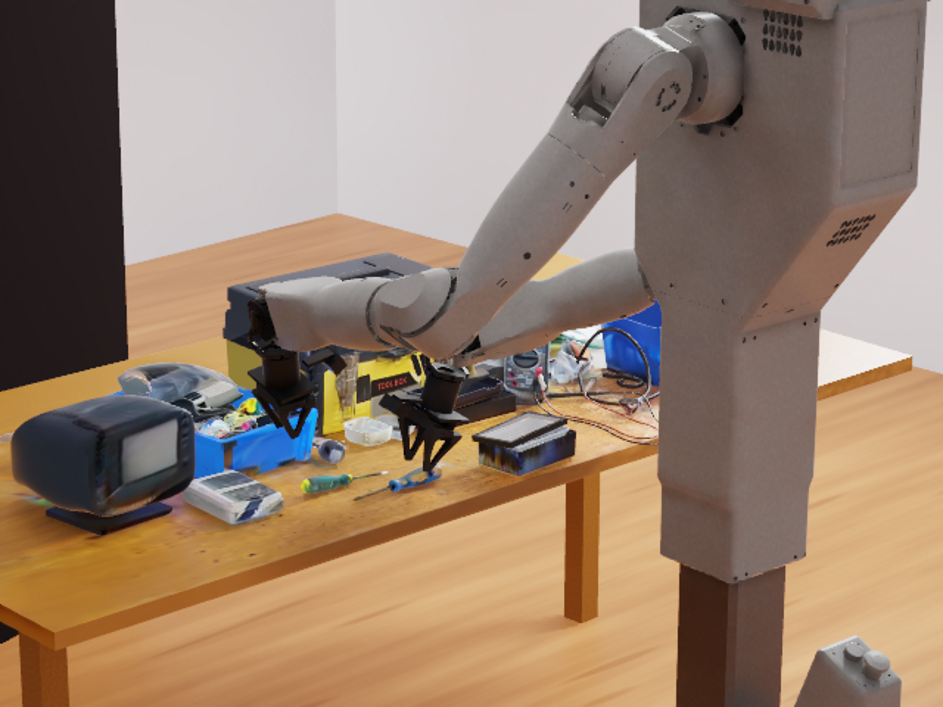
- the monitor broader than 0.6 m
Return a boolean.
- False
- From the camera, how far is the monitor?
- Approximately 4.21 m.
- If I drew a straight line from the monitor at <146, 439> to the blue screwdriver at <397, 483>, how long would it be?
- About 0.43 m apart.
